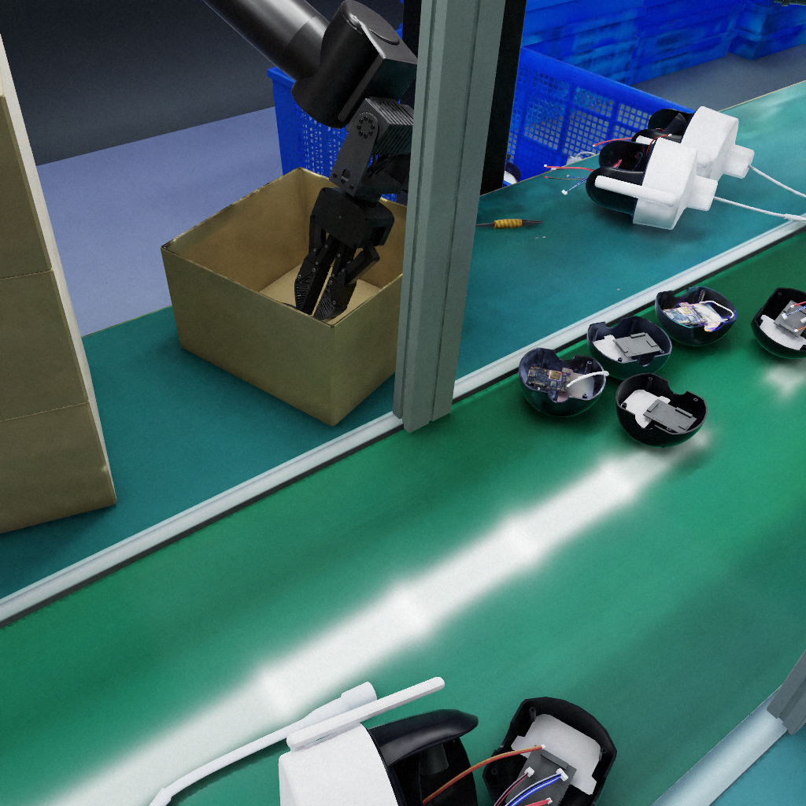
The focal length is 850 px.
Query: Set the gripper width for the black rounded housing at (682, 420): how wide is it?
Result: 0.11m
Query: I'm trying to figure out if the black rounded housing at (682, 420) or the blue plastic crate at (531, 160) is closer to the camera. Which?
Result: the black rounded housing
